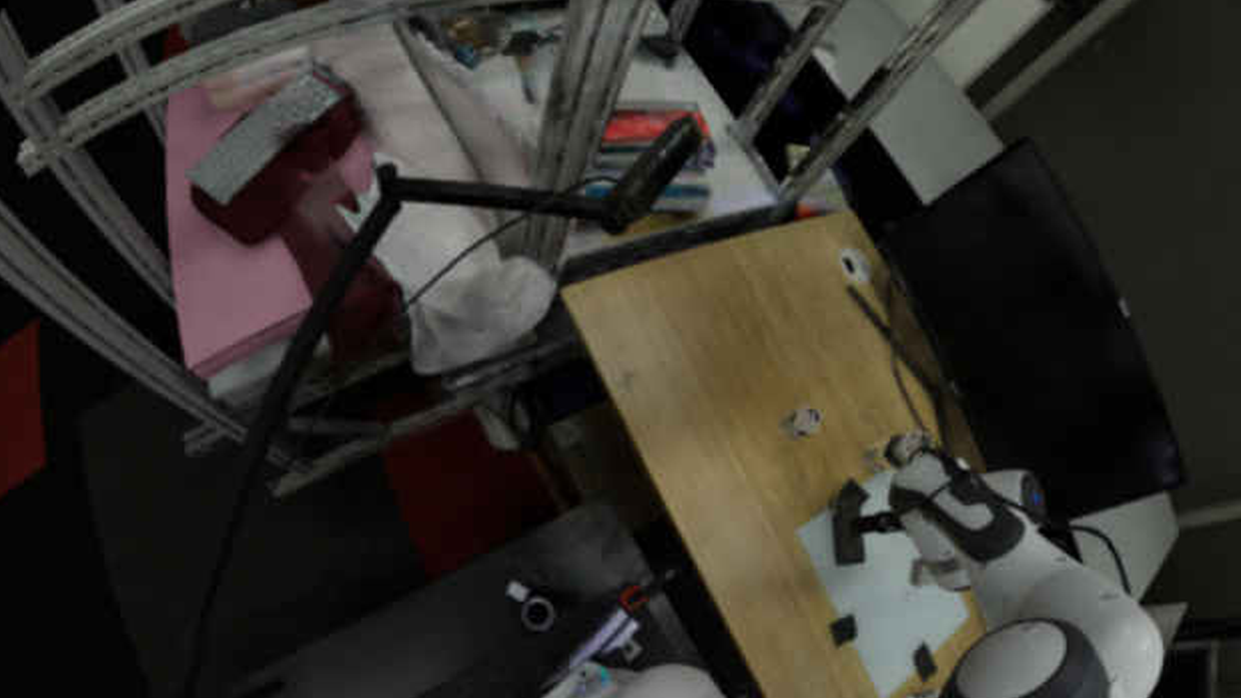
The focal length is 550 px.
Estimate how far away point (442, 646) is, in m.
0.753
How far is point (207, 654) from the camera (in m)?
1.074
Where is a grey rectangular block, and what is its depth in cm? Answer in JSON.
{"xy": [237, 169], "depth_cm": 60.0}
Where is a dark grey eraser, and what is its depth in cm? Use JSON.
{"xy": [845, 540], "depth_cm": 95.0}
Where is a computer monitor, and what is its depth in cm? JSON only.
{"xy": [1035, 305], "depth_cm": 89.5}
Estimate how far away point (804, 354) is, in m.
1.063
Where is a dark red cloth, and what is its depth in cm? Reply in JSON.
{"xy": [289, 181], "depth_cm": 66.8}
